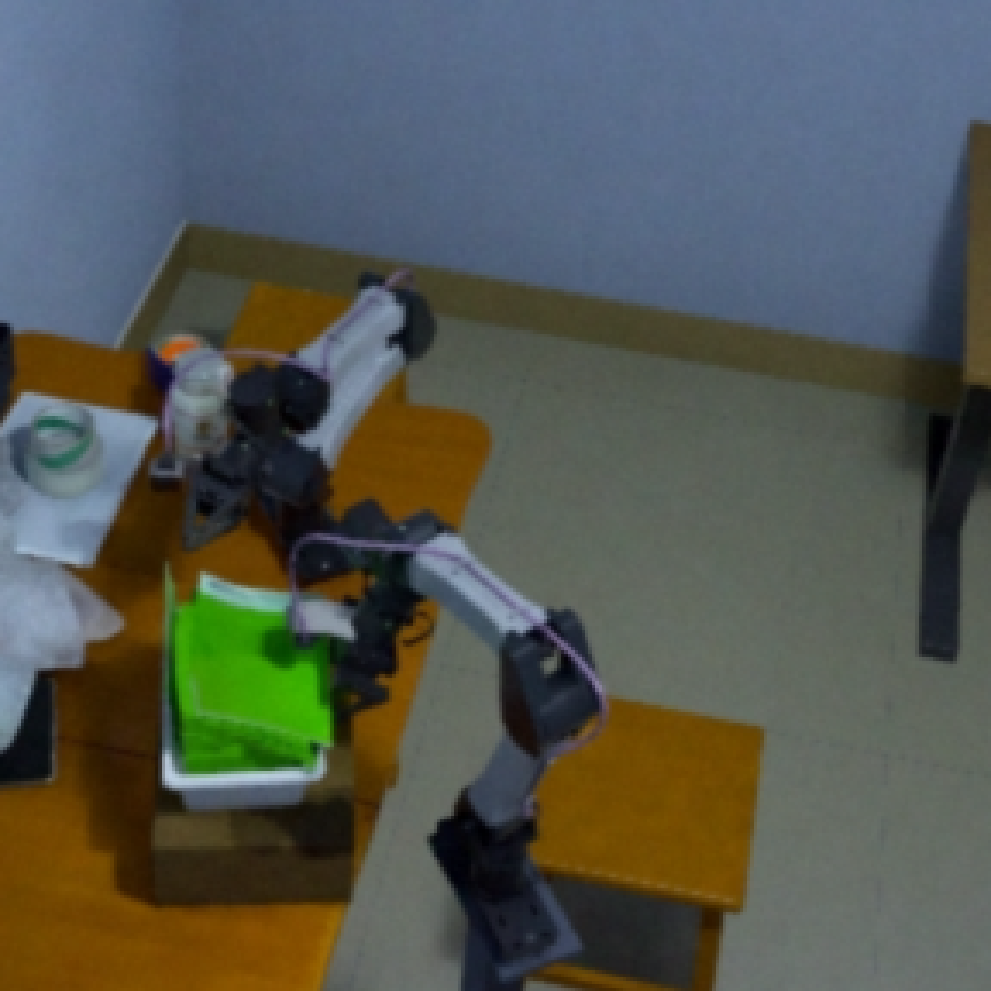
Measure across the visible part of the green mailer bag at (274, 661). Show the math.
True span ~ 16.9 cm
Edges: (189, 641), (329, 674)
Span in pixels = sqrt((329 - 189)**2 + (674 - 641)**2) = 144 px
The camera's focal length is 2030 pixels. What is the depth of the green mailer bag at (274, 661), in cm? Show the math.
Distance = focal length * true span / span in pixels = 2030 * 16.9 / 144 = 238.2 cm
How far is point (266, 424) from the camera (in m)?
2.536
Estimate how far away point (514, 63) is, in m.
4.012
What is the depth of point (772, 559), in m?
3.914
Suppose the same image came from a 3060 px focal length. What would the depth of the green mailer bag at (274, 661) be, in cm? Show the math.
Distance = focal length * true span / span in pixels = 3060 * 16.9 / 144 = 359.1 cm
